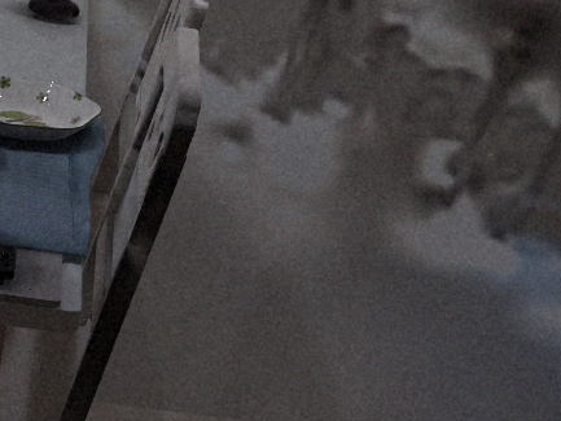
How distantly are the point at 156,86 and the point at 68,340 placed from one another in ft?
1.189

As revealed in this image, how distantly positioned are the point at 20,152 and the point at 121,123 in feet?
2.105

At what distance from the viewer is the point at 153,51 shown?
3628 mm

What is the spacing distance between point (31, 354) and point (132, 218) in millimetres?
285

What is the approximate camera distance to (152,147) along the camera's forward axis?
9.985ft

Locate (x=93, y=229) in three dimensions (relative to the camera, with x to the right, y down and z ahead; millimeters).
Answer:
(-278, 29, 3591)

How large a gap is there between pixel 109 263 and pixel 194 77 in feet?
0.932

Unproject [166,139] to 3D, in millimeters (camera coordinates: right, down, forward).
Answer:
(-134, -83, 2825)

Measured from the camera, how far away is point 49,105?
124.73 inches

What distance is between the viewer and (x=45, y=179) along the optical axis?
2946 millimetres

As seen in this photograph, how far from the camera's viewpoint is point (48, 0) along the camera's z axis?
3609mm

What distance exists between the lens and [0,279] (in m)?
2.629

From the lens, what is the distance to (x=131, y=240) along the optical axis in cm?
284.9

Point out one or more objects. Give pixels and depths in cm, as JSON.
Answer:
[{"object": "hexagonal white tree plate", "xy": [16, 110], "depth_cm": 314.6}]

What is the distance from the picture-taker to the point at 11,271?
262.4cm
